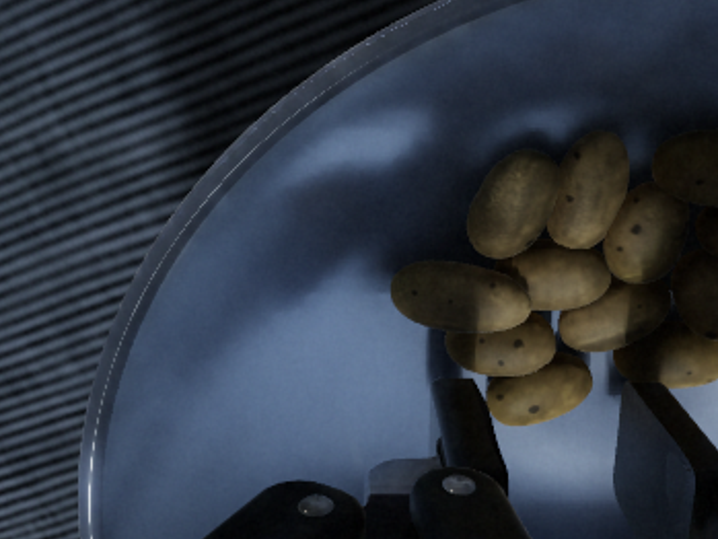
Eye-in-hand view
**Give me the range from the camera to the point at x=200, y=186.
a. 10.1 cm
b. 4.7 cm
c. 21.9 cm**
a.

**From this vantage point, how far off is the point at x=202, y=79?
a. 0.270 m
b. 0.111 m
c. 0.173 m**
c.

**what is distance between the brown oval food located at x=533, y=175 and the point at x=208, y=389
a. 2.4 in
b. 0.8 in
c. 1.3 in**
a.

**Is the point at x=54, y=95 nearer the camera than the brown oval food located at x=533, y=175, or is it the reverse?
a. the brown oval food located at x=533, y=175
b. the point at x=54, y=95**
a.

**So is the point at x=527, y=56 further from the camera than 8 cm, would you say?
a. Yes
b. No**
a.

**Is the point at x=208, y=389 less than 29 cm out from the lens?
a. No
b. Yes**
b.

